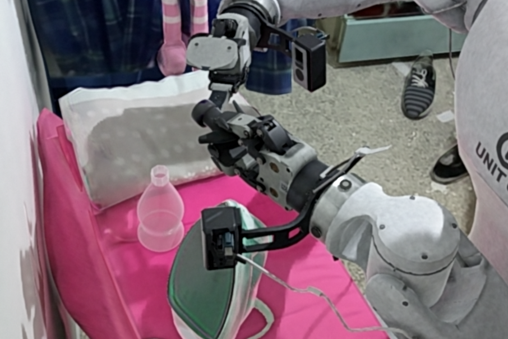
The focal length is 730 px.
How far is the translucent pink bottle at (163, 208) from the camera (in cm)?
103.2
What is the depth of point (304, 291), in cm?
71.1
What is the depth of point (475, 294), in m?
0.674
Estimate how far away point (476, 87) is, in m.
0.695
